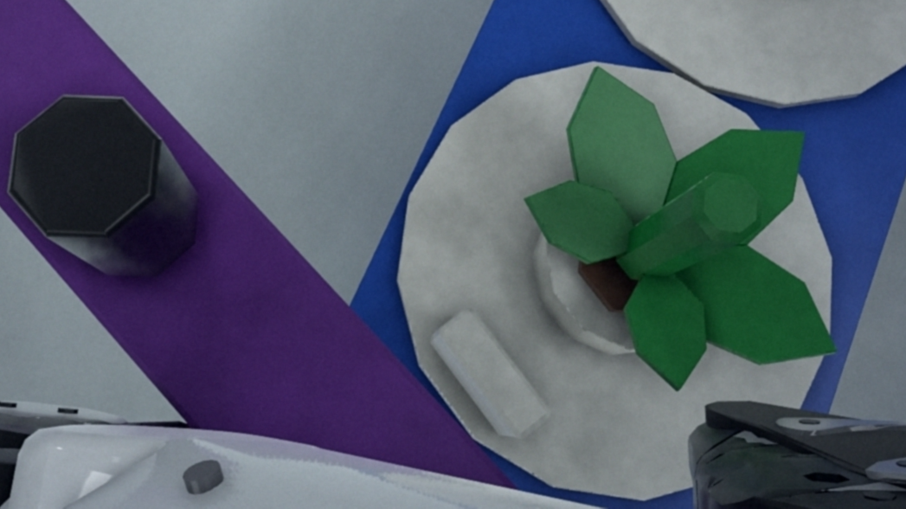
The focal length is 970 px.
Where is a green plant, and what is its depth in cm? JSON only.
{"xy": [664, 209], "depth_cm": 18.3}
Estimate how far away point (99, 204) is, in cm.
10.4
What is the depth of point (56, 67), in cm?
13.9
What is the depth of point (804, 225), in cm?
23.8
